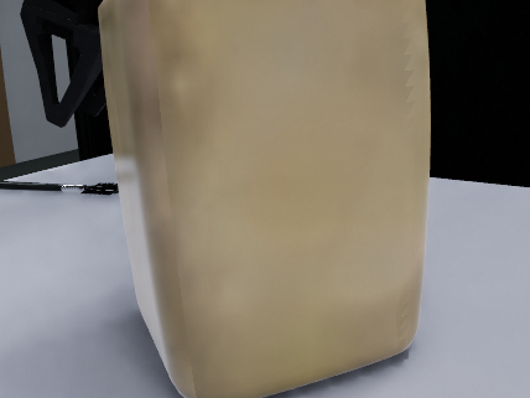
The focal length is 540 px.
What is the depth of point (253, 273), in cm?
12.1
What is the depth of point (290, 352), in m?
0.13
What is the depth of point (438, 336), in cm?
15.3
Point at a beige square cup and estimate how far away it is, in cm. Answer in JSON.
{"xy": [242, 139], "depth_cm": 11.4}
